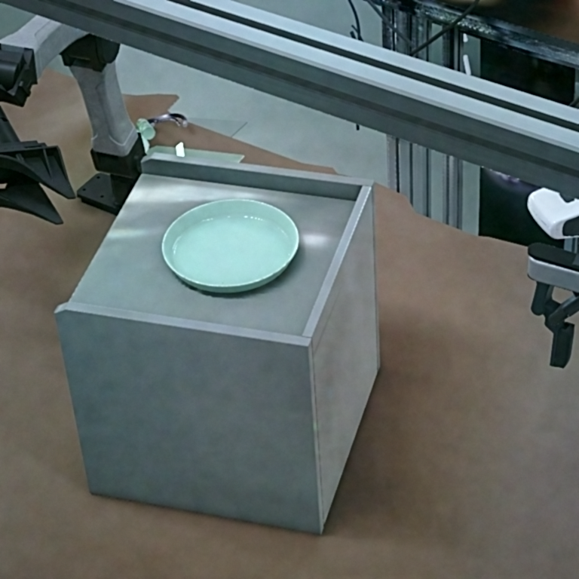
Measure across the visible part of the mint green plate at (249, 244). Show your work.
Physical span ≈ 18.4 cm
Opposite edges: (162, 246), (297, 246)
Span in the image = 297 - 162 = 135 px
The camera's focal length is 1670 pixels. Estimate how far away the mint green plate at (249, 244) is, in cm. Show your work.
Distance = focal length · physical span / span in the image = 1670 · 18.4 / 135 = 227.6 cm
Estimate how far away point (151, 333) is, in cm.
214.5
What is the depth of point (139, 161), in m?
2.792
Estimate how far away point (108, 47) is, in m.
2.581
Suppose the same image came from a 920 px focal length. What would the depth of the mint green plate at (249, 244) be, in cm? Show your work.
Distance = focal length · physical span / span in the image = 920 · 18.4 / 135 = 125.4 cm
